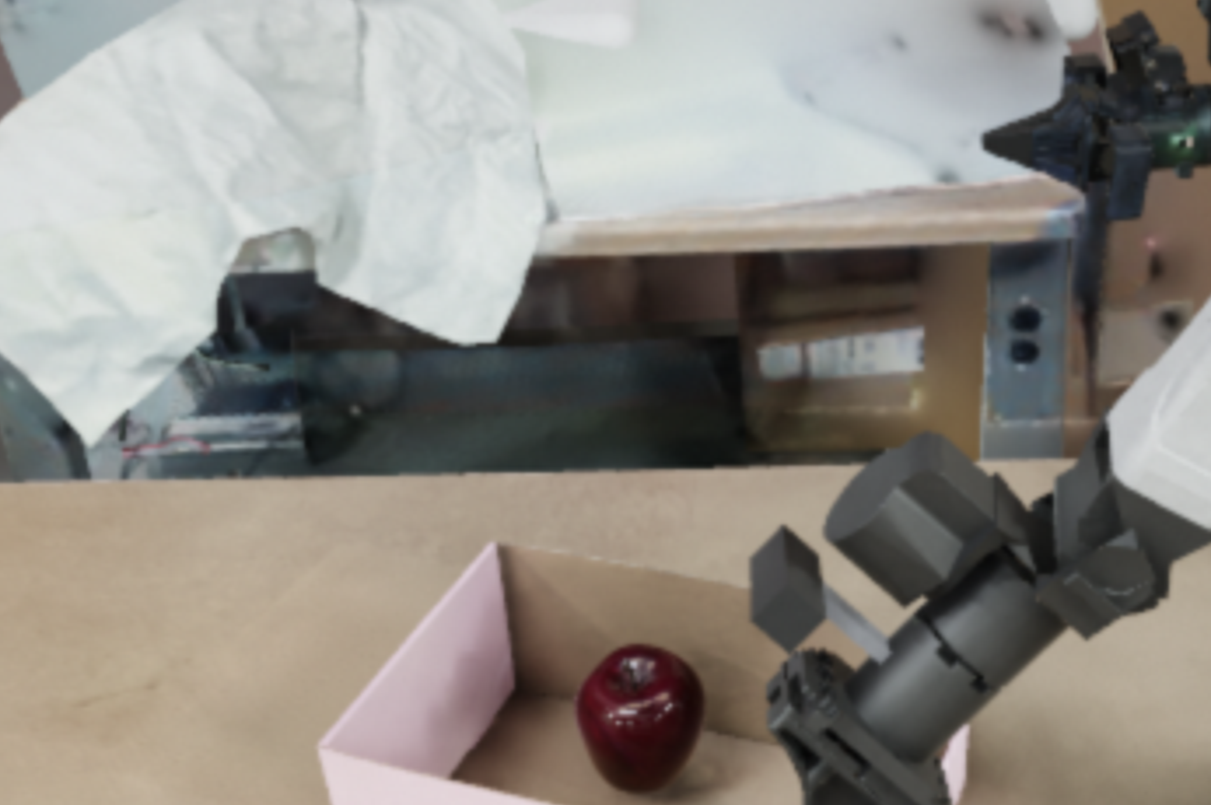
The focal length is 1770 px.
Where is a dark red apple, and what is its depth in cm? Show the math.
Position in the image: (624, 705)
Edges: (592, 765), (692, 665)
Apparent span = sqrt((692 - 592)^2 + (765 - 665)^2) = 141 px
Physical span ≈ 8.6 cm
Depth = focal length * physical span / apparent span = 1770 * 8.6 / 141 = 108.0 cm
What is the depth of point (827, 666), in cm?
88.6
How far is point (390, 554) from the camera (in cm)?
132.3
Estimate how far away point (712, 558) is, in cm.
129.2
